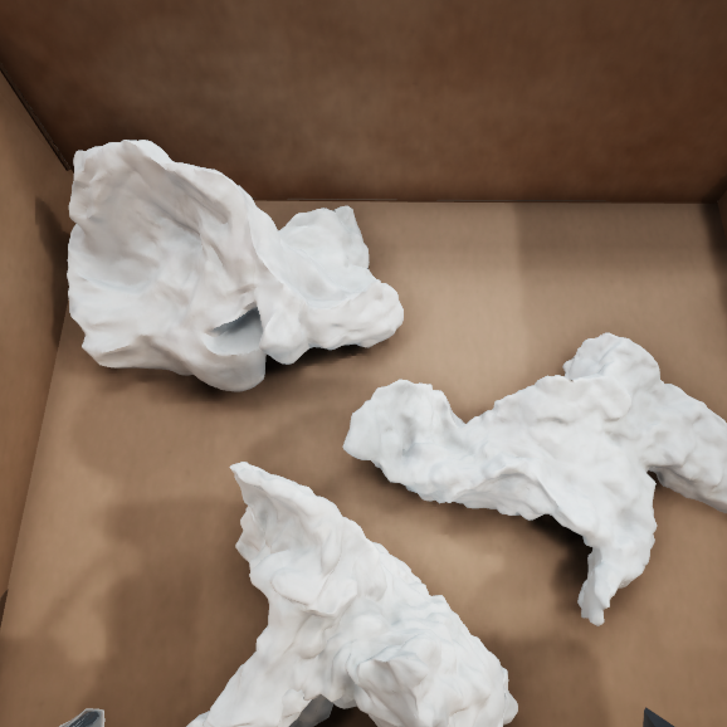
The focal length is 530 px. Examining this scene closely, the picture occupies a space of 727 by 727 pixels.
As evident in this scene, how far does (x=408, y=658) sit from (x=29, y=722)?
9.7 cm

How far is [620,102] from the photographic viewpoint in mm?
134

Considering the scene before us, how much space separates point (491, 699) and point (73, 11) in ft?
0.542

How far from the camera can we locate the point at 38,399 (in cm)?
14.1

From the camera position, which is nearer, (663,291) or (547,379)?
(547,379)

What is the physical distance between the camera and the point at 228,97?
13.7cm

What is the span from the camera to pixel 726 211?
0.158m

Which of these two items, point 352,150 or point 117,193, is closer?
point 117,193

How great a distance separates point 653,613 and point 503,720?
0.047 meters

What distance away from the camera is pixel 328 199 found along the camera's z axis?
0.166m

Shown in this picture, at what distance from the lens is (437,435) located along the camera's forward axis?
0.131 metres

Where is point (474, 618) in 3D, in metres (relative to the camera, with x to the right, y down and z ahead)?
(0.026, 0.061, 0.120)

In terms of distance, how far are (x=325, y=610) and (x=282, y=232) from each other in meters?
0.098

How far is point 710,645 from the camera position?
0.381 feet

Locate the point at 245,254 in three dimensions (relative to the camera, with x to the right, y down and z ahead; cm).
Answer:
(-2.5, -2.3, 11.9)

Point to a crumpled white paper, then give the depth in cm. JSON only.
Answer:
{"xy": [439, 720], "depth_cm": 8.1}

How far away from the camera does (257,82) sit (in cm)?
13.3

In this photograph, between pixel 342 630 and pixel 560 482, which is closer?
pixel 342 630
